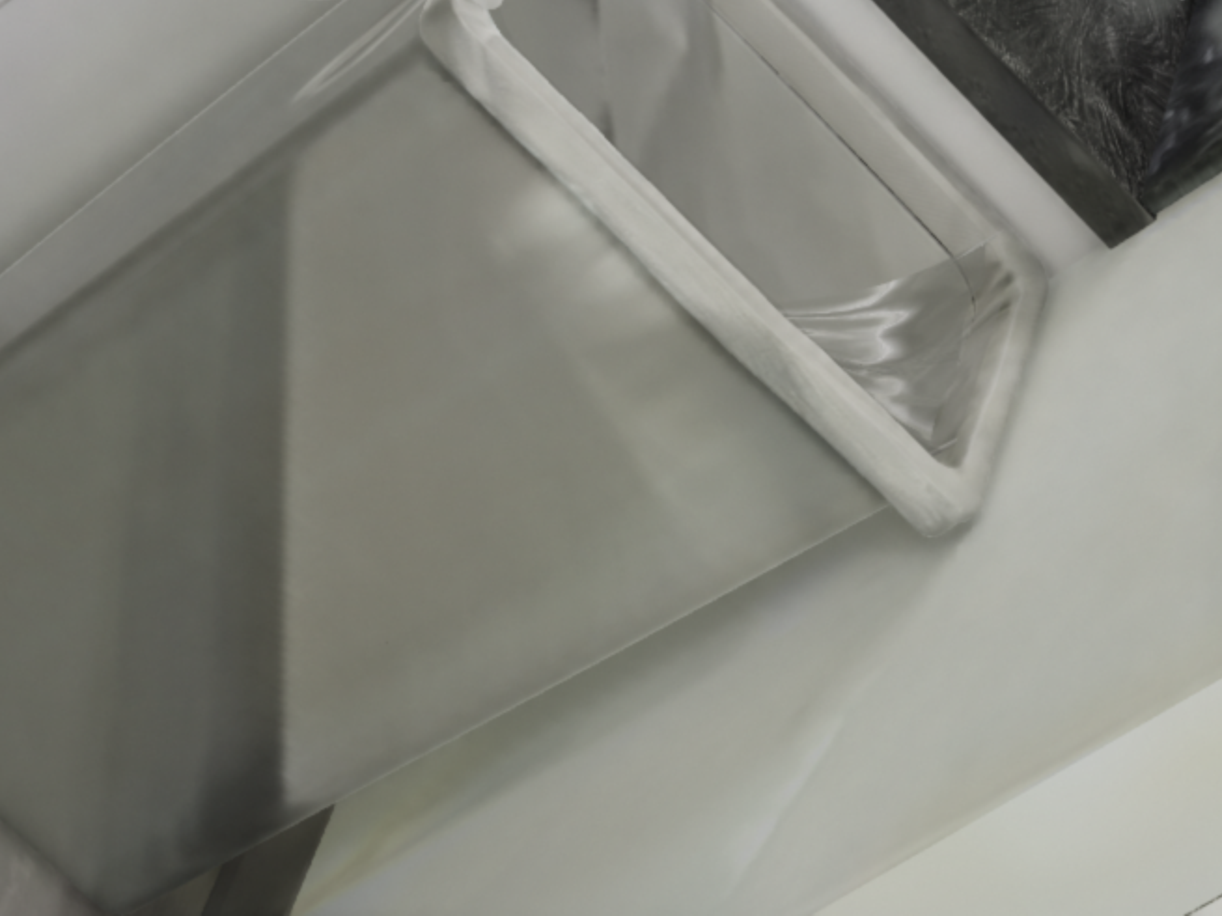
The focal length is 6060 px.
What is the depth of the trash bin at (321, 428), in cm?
404.6
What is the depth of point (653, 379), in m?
3.862
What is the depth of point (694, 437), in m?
3.882
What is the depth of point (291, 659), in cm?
408.8
